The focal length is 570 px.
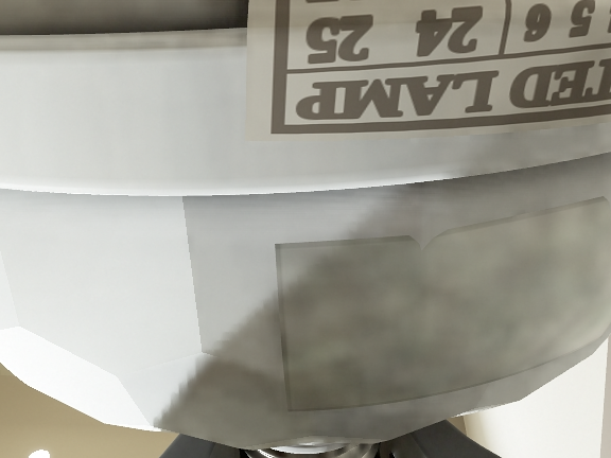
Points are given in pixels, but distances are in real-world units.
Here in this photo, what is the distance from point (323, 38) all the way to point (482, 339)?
0.023 m

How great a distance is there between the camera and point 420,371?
3.8 centimetres

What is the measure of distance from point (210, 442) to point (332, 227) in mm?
60

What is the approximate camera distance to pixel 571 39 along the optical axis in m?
0.027

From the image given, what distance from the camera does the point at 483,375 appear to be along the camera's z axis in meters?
0.040

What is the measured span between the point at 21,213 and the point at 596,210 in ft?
0.117

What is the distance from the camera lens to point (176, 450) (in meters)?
0.080

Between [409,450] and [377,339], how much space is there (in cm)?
5.5

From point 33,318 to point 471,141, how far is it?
3.0cm

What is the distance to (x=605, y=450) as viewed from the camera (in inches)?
34.59

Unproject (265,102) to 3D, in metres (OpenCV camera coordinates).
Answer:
(-0.002, -0.006, 0.026)

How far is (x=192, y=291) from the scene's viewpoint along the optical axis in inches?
1.34

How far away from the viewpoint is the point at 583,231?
37 millimetres

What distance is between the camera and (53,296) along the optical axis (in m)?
0.037

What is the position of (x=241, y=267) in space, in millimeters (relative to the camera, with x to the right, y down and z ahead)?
(-4, 2, 33)

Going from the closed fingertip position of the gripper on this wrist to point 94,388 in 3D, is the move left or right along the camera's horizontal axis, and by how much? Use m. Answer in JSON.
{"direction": "left", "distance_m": 0.016}

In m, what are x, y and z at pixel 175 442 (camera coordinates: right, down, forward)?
(-0.019, 0.031, 0.083)

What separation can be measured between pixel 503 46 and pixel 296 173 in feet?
0.036

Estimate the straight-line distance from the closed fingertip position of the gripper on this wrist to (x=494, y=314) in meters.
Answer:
0.083

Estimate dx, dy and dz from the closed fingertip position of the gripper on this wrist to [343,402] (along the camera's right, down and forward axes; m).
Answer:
(0.002, -0.023, -0.075)

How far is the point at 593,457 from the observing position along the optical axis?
3.836ft
